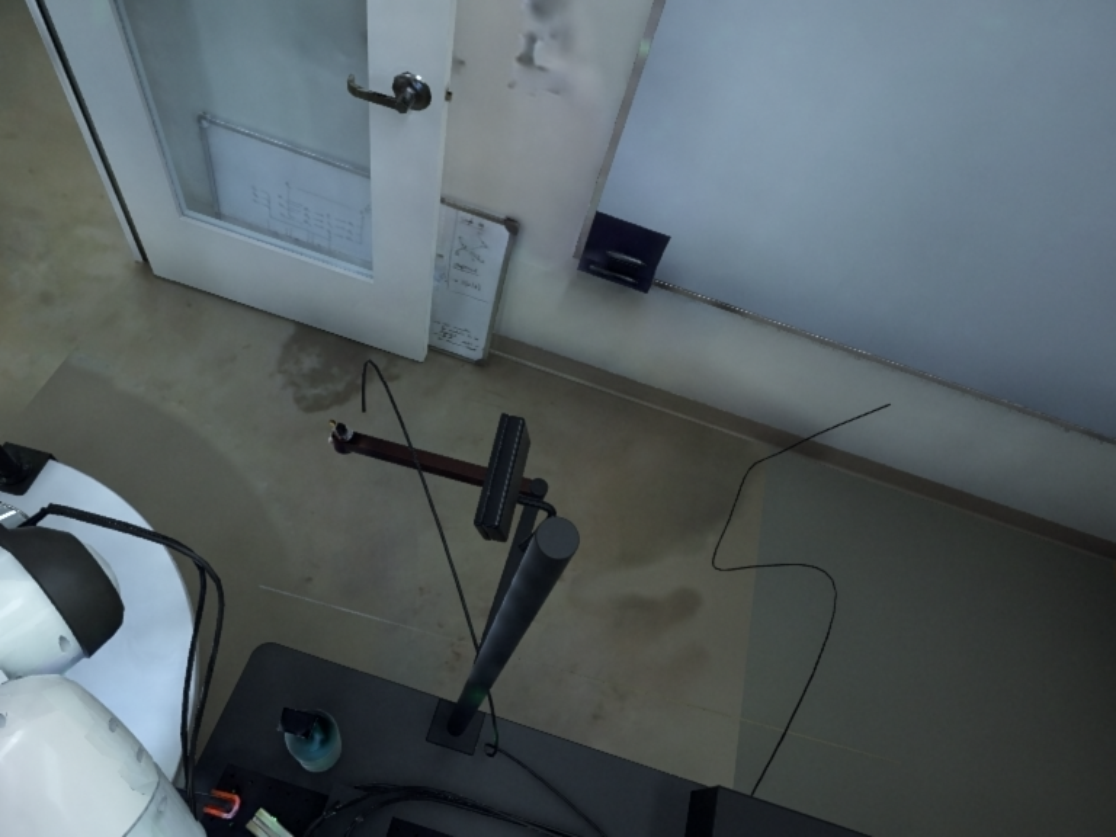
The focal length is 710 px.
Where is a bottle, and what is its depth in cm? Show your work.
Pixel: (307, 746)
Opposite edges: (284, 739), (339, 739)
Apparent span = 339 - 284 = 55 px
Real span: about 6.5 cm
Distance = focal length * real span / apparent span = 710 * 6.5 / 55 = 83.9 cm
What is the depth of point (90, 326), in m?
2.187
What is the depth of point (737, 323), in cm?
206.1
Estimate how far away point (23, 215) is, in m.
2.339
